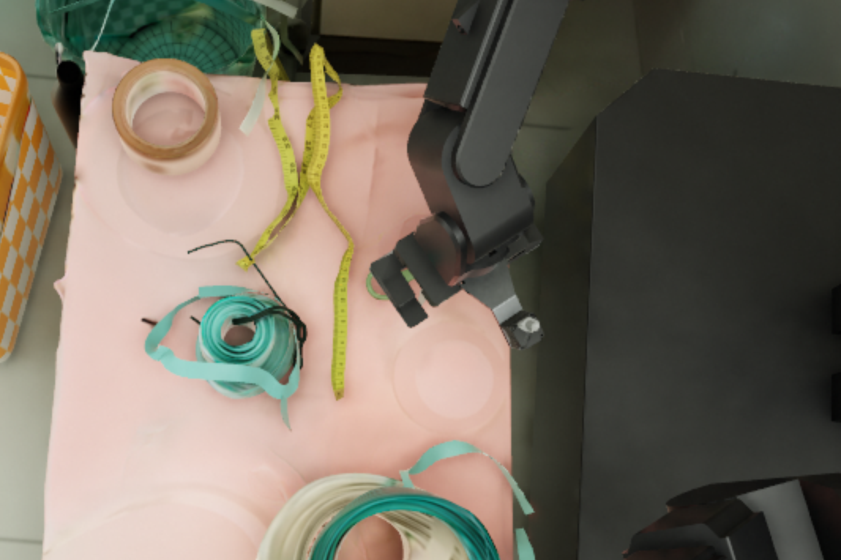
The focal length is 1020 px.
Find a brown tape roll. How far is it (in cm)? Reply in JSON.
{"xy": [156, 160], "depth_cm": 97.9}
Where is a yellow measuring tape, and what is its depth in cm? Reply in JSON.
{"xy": [321, 150], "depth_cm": 101.7}
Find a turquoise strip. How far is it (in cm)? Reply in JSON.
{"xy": [218, 368], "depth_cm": 92.0}
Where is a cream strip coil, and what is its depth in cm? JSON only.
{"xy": [289, 549], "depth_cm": 89.7}
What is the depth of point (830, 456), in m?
1.066
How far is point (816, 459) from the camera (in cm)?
106.5
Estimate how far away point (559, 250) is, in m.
1.216
